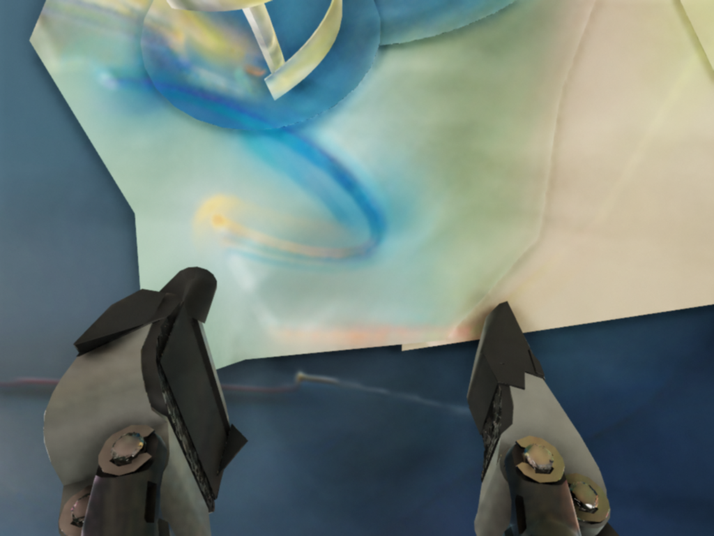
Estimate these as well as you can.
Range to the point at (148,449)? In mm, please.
70 mm
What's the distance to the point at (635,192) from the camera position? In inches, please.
4.6 in
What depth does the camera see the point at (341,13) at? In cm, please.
9.0 cm
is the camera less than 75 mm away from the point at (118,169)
no
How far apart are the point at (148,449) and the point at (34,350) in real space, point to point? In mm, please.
121 mm
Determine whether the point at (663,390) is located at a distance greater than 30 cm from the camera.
no
